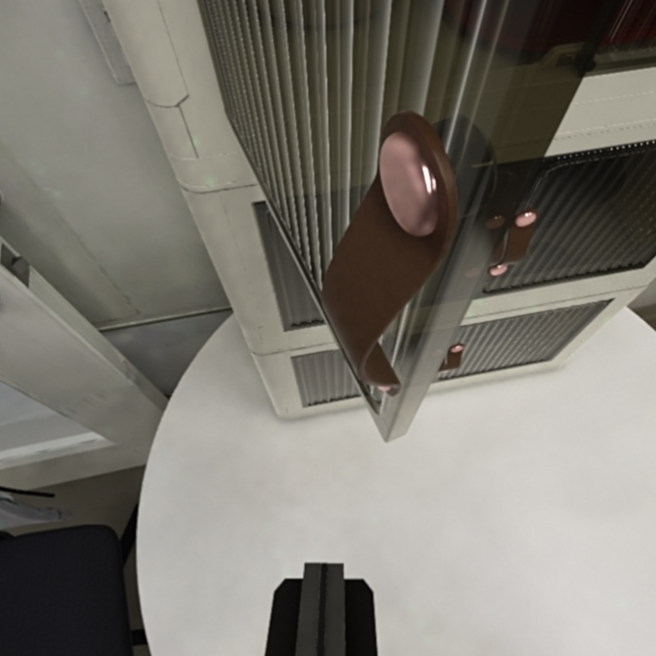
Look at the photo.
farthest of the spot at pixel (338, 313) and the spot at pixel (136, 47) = the spot at pixel (136, 47)
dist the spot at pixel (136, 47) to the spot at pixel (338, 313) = 19.5 centimetres
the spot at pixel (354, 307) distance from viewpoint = 9.6 centimetres
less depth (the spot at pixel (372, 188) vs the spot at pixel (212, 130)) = the spot at pixel (372, 188)
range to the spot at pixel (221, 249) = 36.9 centimetres
